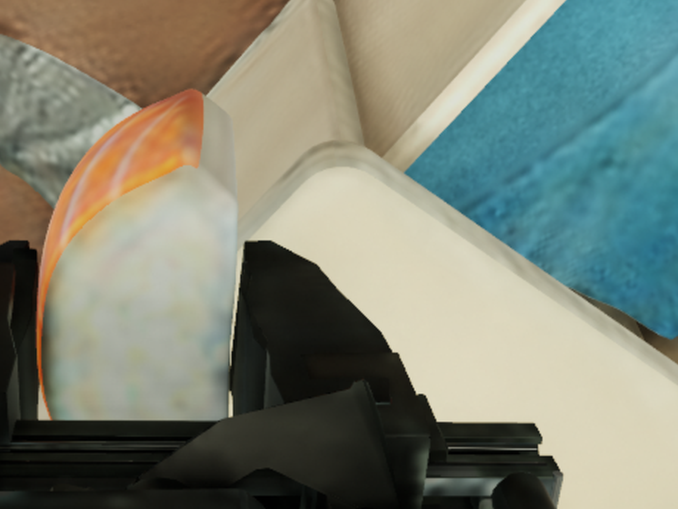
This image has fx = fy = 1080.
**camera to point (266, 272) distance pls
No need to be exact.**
Looks like 15 centimetres.

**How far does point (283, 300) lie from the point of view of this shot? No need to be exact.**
The camera is 14 centimetres from point (283, 300).

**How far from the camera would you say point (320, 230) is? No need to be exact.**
20 centimetres from the camera.

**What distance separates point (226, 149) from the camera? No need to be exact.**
Around 14 centimetres.

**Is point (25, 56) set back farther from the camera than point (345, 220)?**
Yes

